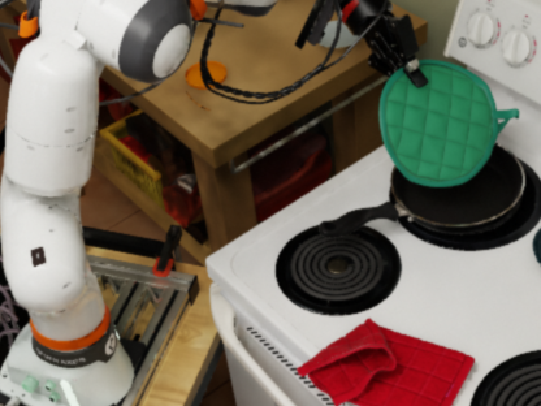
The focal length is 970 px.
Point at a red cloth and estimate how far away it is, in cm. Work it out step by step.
Position in the image: (410, 391)
Opposite edges: (321, 351), (453, 400)
Size in pixels = sqrt((453 - 321)**2 + (400 - 351)**2) = 141 px
Real size ~ 18.9 cm
Depth = focal length * real size / size in pixels = 970 * 18.9 / 141 = 130.0 cm
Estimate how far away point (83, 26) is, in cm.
113.7
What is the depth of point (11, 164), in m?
1.213
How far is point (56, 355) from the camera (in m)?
1.451
